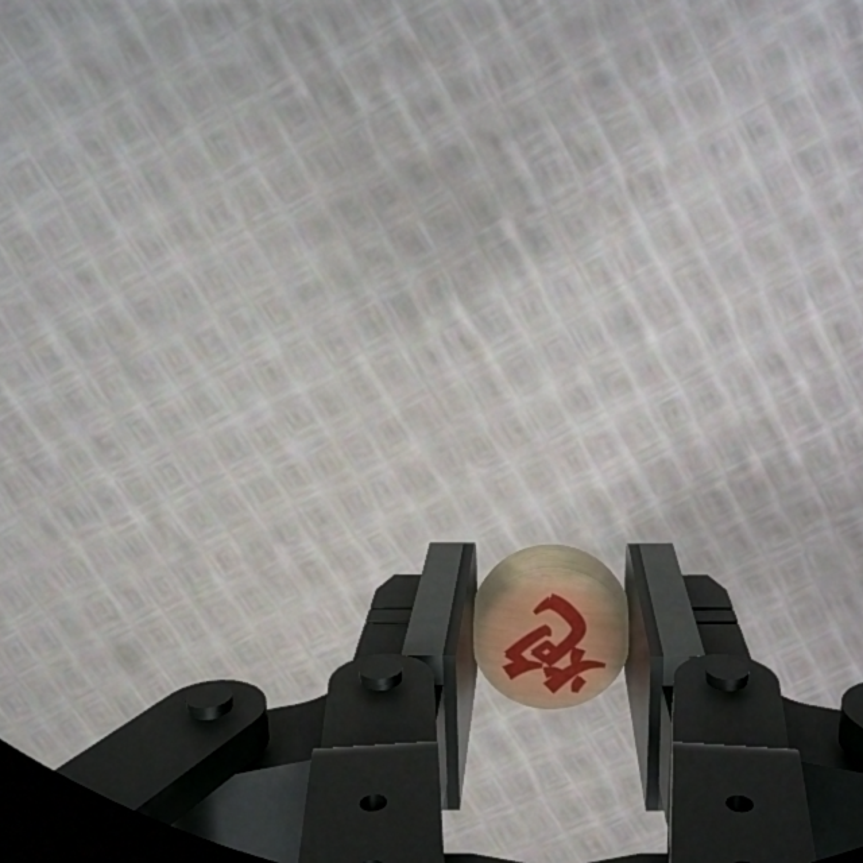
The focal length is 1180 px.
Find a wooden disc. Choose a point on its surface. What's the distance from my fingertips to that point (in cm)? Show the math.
Where the fingertips would meet: pixel (551, 620), depth ≈ 17.4 cm
Wooden disc: pixel (561, 614), depth ≈ 17.1 cm
Forward = object depth − fingertip depth = 17.1 − 17.4 = -0.3 cm
Right of the fingertips ≈ 0.1 cm
Down from the fingertips ≈ -0.1 cm
Straight-line distance = √(forward² + right² + down²) = √((-0.3)² + 0.1² + (-0.1)²) = 0.3 cm
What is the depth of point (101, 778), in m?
0.117
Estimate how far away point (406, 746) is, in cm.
11.4
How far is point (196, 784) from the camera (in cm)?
12.0
